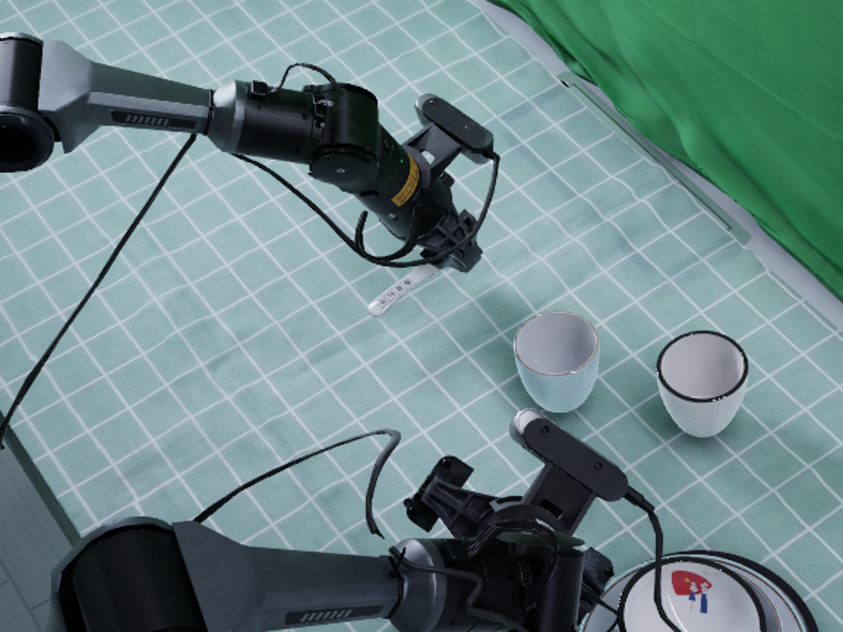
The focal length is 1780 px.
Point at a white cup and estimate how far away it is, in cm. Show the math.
Position in the image: (697, 388)
Edges: (702, 330), (702, 437)
Size in pixels = 437 - 330 = 107 px
Actual size ≈ 9.0 cm
Depth = focal length · actual size / size in pixels = 1780 · 9.0 / 107 = 149.7 cm
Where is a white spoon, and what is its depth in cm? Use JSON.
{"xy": [390, 296], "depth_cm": 157.2}
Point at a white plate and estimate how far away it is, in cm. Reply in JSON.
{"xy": [789, 591], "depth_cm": 139.3}
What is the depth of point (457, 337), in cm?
160.7
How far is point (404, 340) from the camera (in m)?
1.61
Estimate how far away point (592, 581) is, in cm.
125.0
